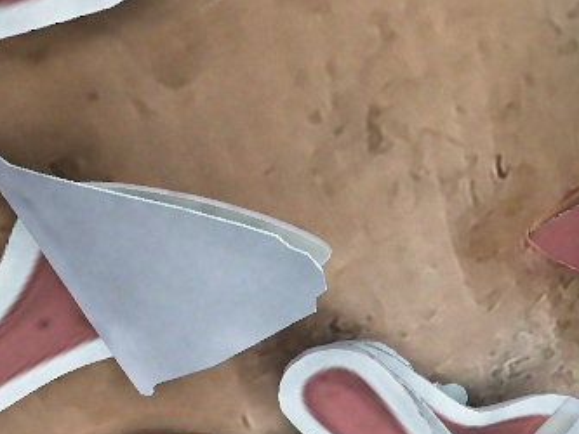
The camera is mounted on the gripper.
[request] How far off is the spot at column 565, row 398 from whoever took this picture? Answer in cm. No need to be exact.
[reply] 37 centimetres
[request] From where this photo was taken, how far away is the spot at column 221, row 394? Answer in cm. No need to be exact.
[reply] 31 centimetres
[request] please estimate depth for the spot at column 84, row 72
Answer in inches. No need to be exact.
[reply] 9 inches
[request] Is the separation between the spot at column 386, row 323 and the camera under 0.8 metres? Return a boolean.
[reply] true
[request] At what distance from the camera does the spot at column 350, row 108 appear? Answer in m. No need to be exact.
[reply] 0.27 metres
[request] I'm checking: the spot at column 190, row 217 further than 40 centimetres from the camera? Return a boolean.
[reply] false
